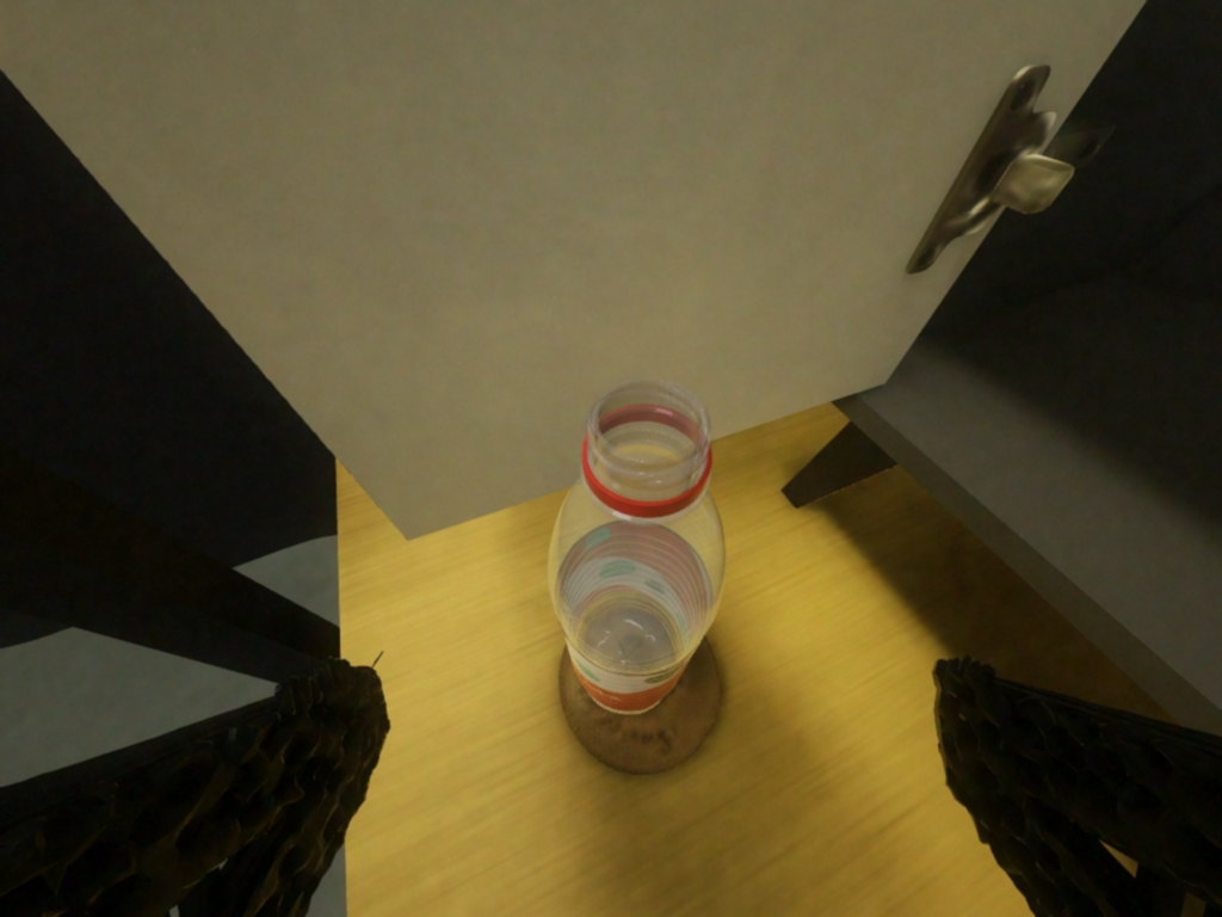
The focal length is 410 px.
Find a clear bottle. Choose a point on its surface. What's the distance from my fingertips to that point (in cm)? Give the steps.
Where the fingertips would meet: pixel (654, 702), depth ≈ 6.9 cm
Clear bottle: pixel (654, 469), depth ≈ 8.0 cm
Forward = object depth − fingertip depth = 8.0 − 6.9 = 1.1 cm
Right of the fingertips ≈ 0.1 cm
Down from the fingertips ≈ -3.9 cm
Distance = √(forward² + right² + down²) = √(1.1² + 0.1² + (-3.9)²) = 4.1 cm
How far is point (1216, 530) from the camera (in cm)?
17.8
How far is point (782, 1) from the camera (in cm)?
8.6
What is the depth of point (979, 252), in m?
0.222
